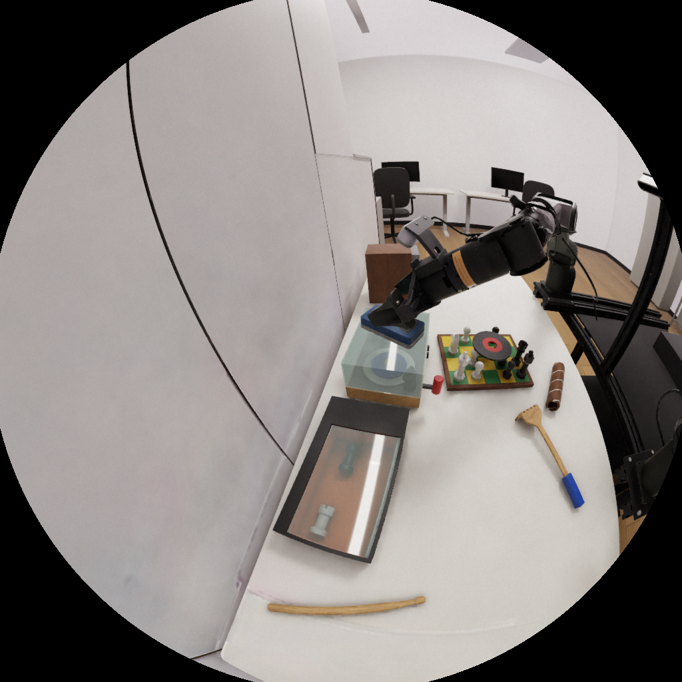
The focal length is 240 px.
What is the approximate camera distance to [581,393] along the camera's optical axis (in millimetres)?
334

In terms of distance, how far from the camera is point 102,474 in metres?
0.090

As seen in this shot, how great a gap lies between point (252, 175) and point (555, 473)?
62.9 centimetres

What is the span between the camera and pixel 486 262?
9.46 inches

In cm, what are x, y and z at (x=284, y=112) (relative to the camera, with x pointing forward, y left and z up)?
(26.2, 9.2, 37.0)

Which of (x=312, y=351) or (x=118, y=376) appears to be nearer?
(x=118, y=376)

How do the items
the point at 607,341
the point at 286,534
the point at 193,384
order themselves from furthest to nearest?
the point at 607,341, the point at 286,534, the point at 193,384

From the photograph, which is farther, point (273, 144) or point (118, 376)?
point (273, 144)

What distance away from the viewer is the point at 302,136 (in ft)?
1.089

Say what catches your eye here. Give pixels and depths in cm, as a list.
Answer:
- drumstick (335, 610): 16.6 cm
- black box (355, 431): 34.5 cm
- record player (386, 366): 37.5 cm
- tube (555, 395): 32.4 cm

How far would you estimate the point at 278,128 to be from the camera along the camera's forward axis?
259 mm

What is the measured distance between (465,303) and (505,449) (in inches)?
17.48

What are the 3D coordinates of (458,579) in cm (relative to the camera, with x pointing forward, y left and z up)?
(17.9, -15.4, -31.3)

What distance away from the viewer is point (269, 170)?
10.49 inches

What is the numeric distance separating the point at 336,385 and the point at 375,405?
0.413 ft

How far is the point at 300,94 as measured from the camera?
291 millimetres

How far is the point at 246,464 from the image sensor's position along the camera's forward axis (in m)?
0.265

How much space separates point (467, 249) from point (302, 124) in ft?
1.244
